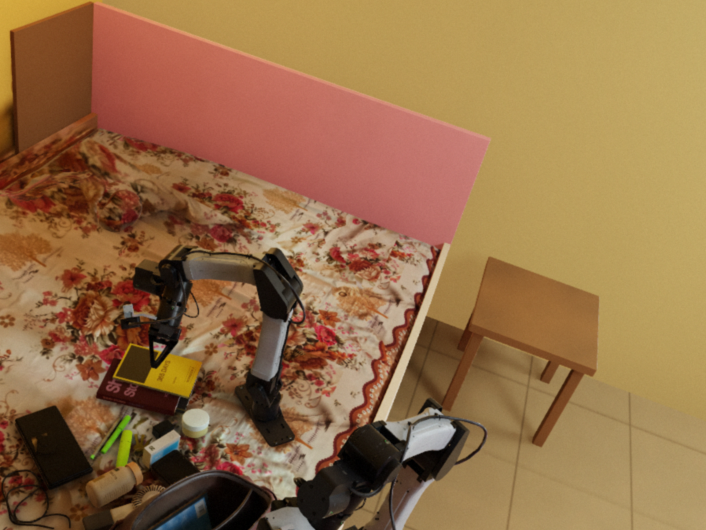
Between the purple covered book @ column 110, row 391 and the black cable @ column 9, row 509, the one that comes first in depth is the black cable.
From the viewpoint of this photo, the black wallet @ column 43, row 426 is 1.63m away.
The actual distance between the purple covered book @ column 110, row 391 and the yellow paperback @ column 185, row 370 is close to 0.19m.
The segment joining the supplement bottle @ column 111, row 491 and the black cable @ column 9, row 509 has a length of 0.19m.
